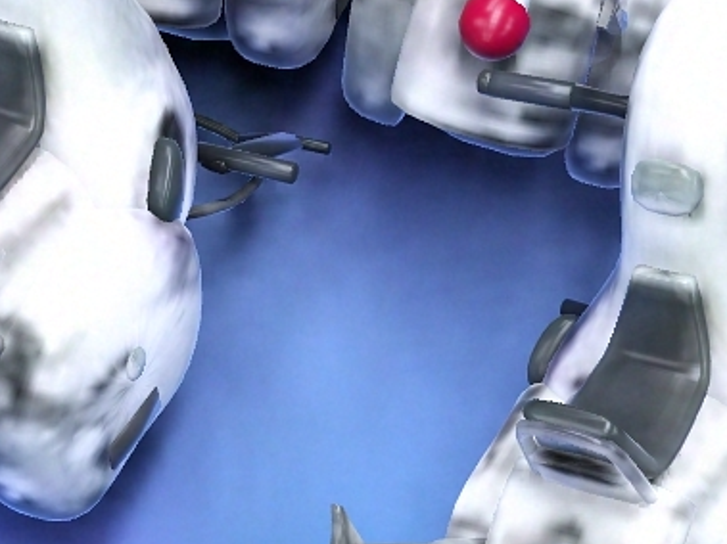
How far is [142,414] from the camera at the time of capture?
1.560ft

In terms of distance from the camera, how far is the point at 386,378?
519 mm

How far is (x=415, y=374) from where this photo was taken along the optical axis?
0.520 meters

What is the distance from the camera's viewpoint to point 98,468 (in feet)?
1.539

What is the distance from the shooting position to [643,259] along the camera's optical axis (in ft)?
1.498

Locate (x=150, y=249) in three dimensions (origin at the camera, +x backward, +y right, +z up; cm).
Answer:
(-46.6, -3.5, 0.4)

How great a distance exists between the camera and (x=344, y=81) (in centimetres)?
51.6

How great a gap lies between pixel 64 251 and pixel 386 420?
0.084 m

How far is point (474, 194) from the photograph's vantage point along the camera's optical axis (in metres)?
0.536

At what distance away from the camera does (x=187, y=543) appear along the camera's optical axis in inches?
19.76

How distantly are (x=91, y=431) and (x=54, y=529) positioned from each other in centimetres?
4.3

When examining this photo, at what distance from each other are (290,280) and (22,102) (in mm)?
82

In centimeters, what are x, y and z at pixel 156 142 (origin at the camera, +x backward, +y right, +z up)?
(-47.1, -3.5, 2.2)

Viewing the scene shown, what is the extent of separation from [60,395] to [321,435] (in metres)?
0.074

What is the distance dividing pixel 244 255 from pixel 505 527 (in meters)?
0.100

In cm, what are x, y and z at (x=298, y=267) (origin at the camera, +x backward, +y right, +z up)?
(-52.6, -1.2, 0.1)

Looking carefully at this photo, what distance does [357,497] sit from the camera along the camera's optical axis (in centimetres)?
50.9

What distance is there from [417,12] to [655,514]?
101mm
